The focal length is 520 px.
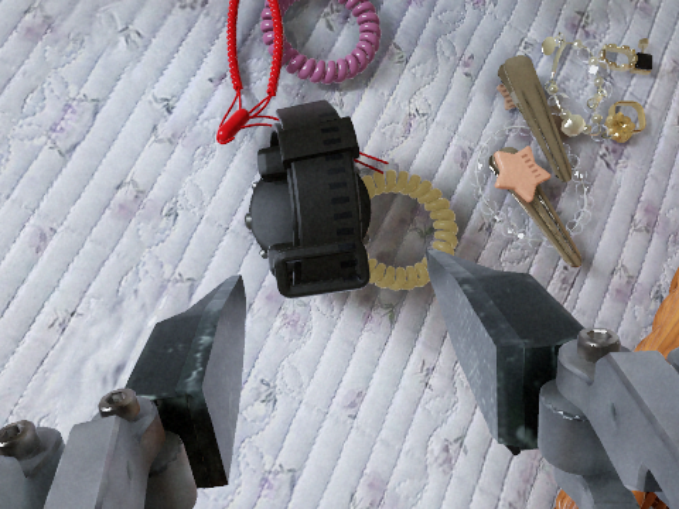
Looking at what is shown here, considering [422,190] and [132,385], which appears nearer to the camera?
[132,385]

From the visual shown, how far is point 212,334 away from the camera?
94mm

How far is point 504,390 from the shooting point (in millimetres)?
84

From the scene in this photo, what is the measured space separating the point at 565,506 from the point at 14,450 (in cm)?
20.4

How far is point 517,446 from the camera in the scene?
0.288 feet

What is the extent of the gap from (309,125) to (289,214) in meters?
0.05

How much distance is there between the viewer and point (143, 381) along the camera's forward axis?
0.274ft

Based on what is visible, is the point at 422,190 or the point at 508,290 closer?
the point at 508,290

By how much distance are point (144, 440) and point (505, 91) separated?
0.769 feet

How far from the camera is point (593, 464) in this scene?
0.246 feet

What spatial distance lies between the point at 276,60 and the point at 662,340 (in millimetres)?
181

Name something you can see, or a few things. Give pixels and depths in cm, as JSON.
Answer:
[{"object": "red cord bracelet", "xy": [234, 122], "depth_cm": 20.8}, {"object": "purple coil hair tie", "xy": [307, 68], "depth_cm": 22.6}, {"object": "black wristwatch", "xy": [309, 200], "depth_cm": 16.4}, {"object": "clear bracelet", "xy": [477, 167], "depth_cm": 23.9}, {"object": "metallic hair clip", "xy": [525, 81], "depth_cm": 24.2}, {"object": "cream coil hair tie", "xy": [437, 208], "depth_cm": 22.9}]

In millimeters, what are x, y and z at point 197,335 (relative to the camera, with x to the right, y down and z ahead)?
(-26, 15, 94)

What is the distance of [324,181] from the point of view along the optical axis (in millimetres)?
164

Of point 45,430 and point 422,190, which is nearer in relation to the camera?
point 45,430

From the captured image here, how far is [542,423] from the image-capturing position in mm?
78

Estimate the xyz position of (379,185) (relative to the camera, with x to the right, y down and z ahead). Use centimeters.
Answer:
(1.7, -3.0, 22.4)

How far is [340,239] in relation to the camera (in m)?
0.17
